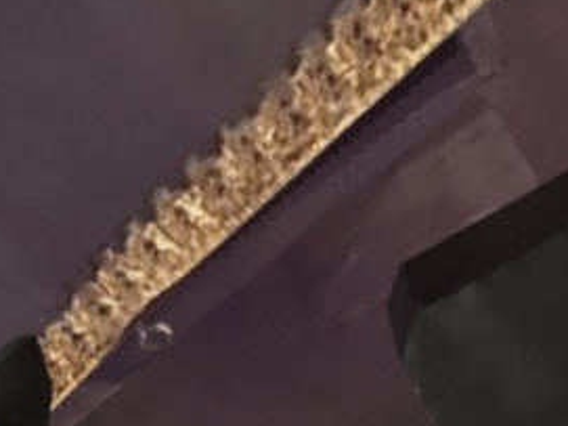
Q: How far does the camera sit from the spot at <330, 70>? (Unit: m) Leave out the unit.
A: 0.183
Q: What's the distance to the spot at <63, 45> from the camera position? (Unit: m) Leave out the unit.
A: 0.185
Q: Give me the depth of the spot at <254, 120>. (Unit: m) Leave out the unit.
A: 0.188
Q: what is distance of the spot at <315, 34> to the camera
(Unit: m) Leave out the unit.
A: 0.182
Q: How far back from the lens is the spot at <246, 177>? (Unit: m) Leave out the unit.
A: 0.193
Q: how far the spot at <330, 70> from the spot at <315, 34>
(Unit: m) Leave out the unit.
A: 0.011
